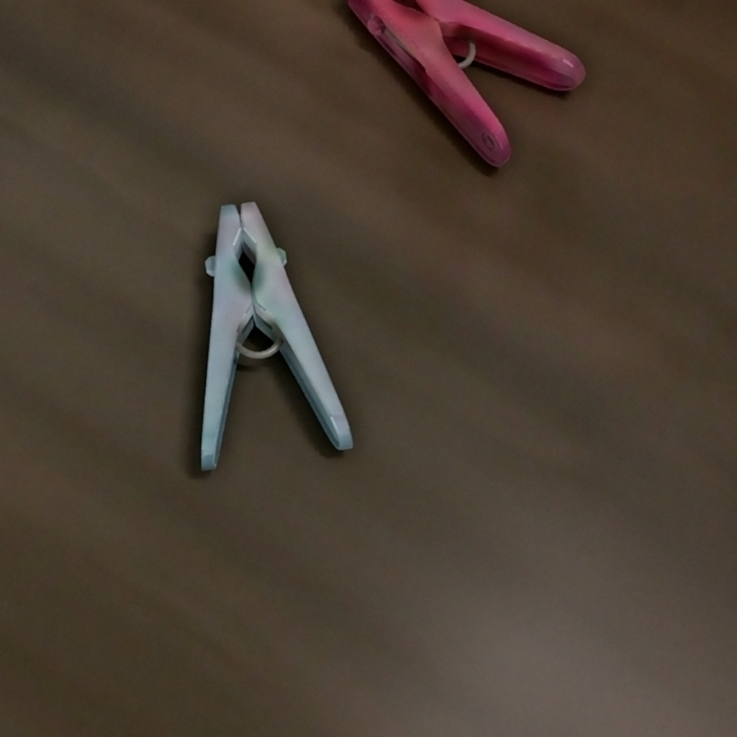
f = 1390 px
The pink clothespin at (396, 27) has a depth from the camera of 0.312 m.
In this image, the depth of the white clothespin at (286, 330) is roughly 0.281 m.
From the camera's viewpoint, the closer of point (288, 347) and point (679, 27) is point (288, 347).
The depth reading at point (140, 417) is 0.286 m.
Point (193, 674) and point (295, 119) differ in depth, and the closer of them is point (193, 674).
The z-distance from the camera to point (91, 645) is 0.268 m.
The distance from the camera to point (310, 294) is 0.299 m.
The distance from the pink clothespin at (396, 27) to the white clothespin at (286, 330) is 0.079 m.
